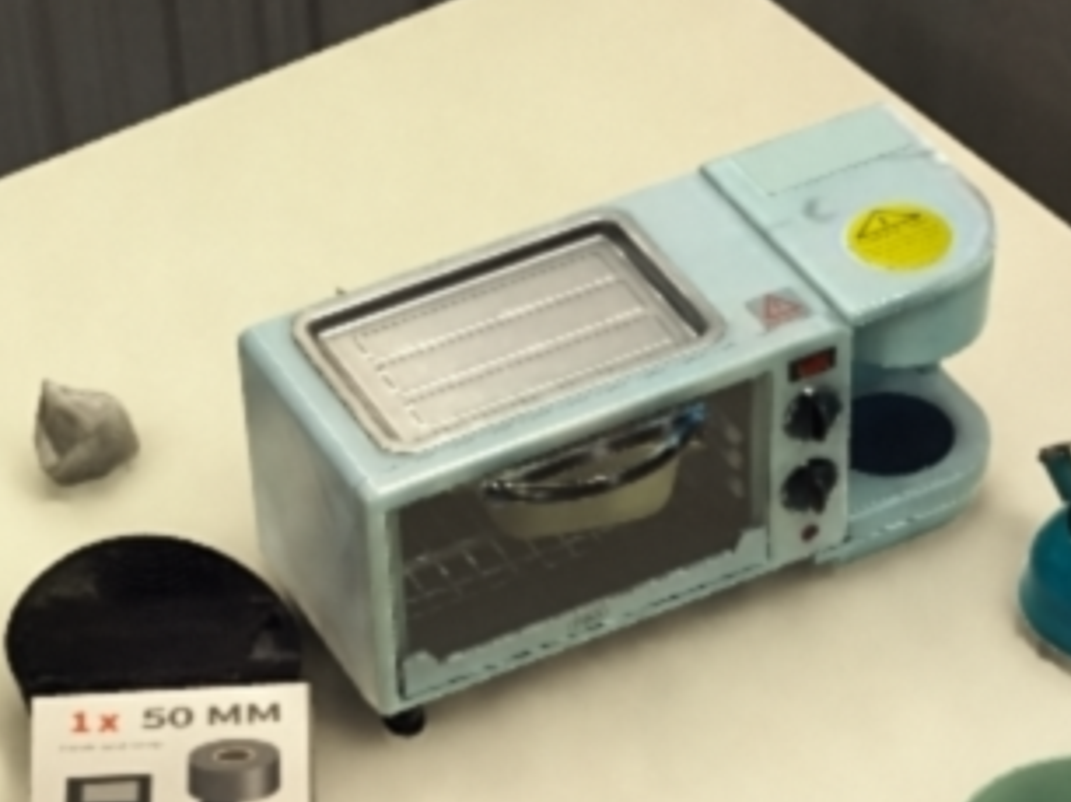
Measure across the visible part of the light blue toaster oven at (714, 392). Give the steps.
Actual size: about 46.5 cm
Opposite edges: (263, 555), (990, 294)
Size in the image = sqrt((990 - 263)^2 + (555 - 294)^2) = 772 px
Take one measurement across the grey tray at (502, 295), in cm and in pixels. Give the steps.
Actual size: about 22.9 cm
Opposite edges: (332, 391), (678, 267)
Size in the image = sqrt((678 - 332)^2 + (391 - 267)^2) = 368 px
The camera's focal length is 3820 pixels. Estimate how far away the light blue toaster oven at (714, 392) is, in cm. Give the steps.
Depth = focal length * actual size / size in the image = 3820 * 46.5 / 772 = 230.1 cm
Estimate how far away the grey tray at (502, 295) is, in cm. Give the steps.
Depth = focal length * actual size / size in the image = 3820 * 22.9 / 368 = 237.7 cm
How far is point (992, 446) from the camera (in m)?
2.459
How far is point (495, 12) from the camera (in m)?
2.879
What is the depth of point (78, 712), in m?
2.273
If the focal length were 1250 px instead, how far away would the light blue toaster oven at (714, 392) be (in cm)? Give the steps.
Depth = focal length * actual size / size in the image = 1250 * 46.5 / 772 = 75.3 cm
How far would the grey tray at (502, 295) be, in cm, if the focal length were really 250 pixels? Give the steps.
Depth = focal length * actual size / size in the image = 250 * 22.9 / 368 = 15.6 cm
